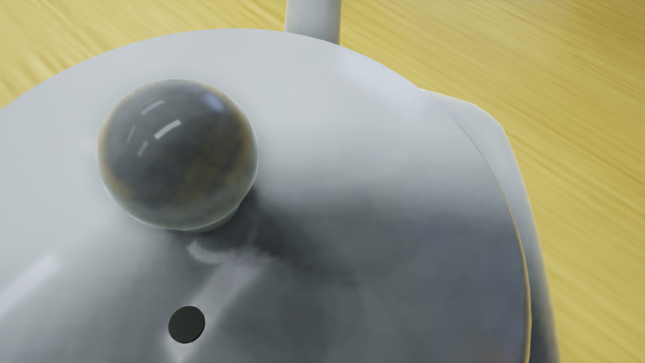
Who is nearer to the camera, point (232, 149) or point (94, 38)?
Point (232, 149) is closest.
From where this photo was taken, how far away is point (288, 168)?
Point (288, 168) sits about 0.031 m away.
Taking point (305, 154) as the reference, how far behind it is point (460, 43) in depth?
Point (460, 43) is farther by 0.132 m.
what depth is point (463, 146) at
It's 0.036 m away.
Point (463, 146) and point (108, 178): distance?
It comes to 0.029 m.
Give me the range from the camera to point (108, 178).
It's 0.020 m away.
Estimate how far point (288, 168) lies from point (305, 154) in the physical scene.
0.002 m or so.
